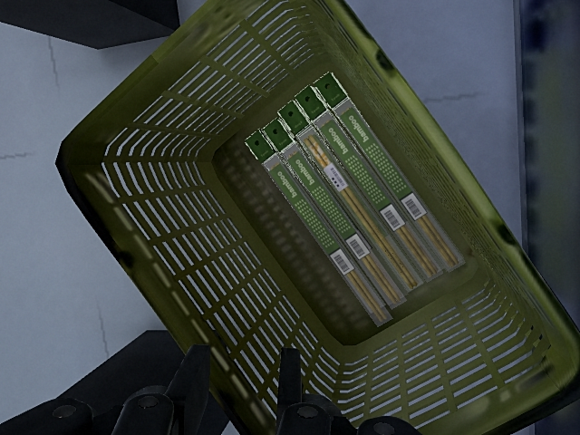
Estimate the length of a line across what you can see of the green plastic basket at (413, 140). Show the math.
Real size ≈ 29.8 cm
Edge pixels: (182, 350), (458, 153)
Size in pixels = √((458 − 182)² + (350 − 153)²) = 339 px
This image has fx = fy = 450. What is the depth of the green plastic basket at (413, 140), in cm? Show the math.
Distance = focal length × real size / size in pixels = 450 × 29.8 / 339 = 39.6 cm
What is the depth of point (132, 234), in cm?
44.4
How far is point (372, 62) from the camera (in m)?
0.342
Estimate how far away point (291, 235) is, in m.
0.625
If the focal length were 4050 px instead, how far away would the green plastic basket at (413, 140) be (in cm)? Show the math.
Distance = focal length × real size / size in pixels = 4050 × 29.8 / 339 = 356.0 cm
